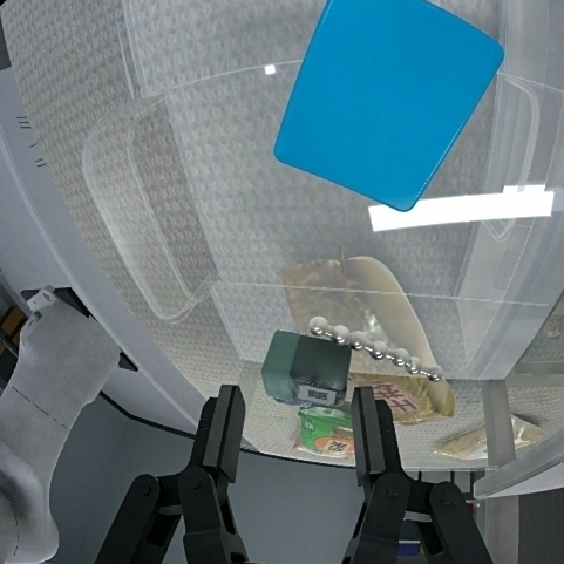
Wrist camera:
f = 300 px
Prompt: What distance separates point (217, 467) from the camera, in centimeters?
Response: 8.6cm

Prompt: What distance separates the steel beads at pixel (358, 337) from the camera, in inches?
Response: 4.5in

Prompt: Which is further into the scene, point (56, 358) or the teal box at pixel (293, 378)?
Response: point (56, 358)

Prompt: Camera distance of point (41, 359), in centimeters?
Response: 28.0cm

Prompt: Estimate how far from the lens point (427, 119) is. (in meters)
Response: 0.043m

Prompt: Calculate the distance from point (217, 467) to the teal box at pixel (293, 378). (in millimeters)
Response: 46mm

